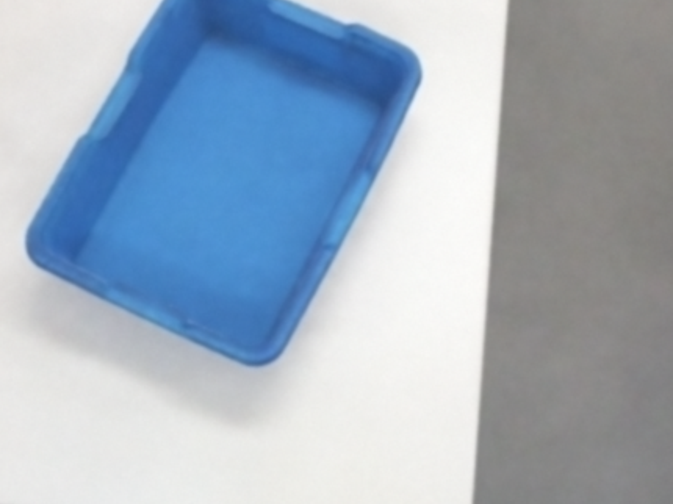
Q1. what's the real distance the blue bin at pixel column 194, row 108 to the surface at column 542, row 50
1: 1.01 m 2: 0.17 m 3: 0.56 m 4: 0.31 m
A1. 1

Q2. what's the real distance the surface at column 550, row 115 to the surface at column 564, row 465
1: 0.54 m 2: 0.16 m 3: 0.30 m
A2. 1

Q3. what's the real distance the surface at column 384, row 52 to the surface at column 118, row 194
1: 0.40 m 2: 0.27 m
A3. 2

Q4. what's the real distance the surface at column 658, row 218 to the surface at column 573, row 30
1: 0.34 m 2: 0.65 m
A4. 1

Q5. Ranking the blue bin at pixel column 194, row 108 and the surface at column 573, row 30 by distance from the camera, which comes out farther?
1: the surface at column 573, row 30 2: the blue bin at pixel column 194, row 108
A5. 1

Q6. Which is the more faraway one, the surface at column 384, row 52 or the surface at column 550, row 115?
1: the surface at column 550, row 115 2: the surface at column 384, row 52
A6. 1

